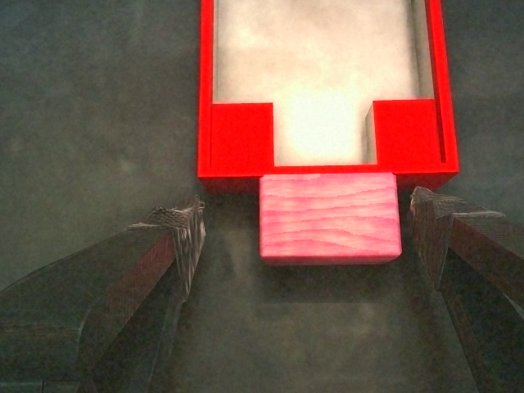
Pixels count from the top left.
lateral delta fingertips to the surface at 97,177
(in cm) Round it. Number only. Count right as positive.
-7

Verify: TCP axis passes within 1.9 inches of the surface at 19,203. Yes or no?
no

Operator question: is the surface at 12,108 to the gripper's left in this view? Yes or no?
yes

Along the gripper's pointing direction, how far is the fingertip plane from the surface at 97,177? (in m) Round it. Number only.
0.02

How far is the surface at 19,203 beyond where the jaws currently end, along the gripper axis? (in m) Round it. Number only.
0.01

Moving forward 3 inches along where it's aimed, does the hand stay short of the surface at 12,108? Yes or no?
no

